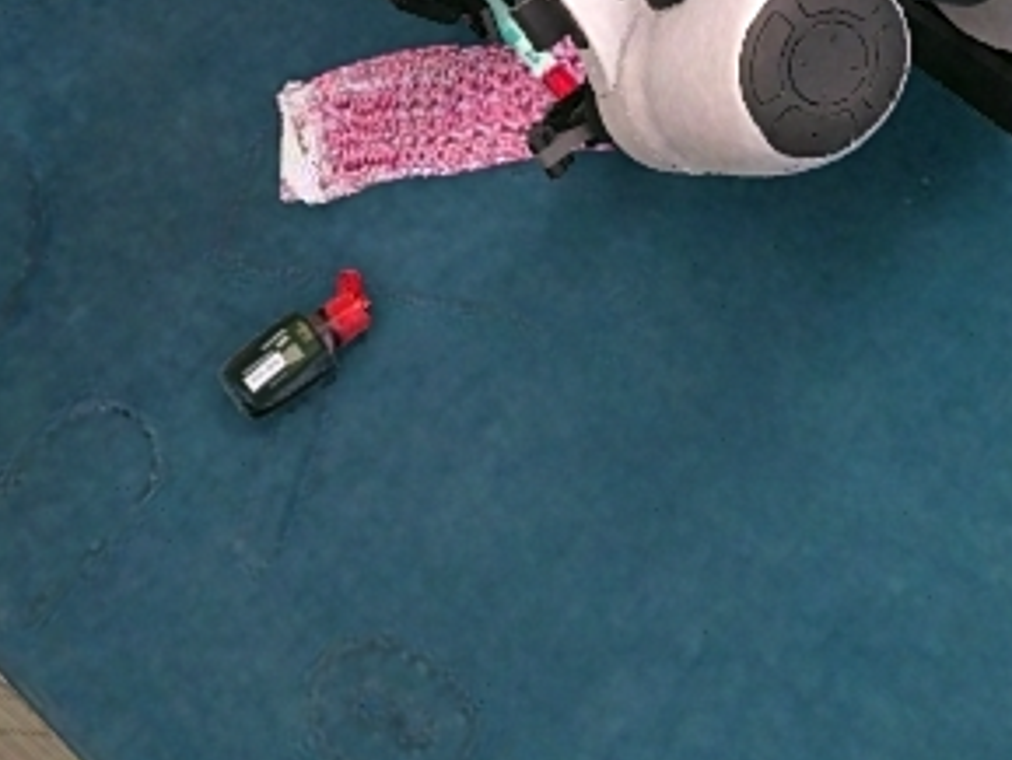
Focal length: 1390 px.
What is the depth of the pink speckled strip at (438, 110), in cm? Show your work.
Physical size ≈ 6.3 cm
Edges: (385, 118), (475, 105)
Size in pixels = √((475 - 385)² + (118 - 105)²) = 91 px
Distance from the camera = focal length × physical size / size in pixels = 1390 × 6.3 / 91 = 96.2 cm
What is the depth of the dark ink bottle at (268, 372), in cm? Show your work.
Physical size ≈ 6.8 cm
Edges: (234, 398), (318, 335)
Size in pixels = √((318 - 234)² + (398 - 335)²) = 105 px
Distance from the camera = focal length × physical size / size in pixels = 1390 × 6.8 / 105 = 90.0 cm
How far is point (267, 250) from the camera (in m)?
0.952
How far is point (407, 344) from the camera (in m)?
0.924
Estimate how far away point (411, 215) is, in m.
0.945
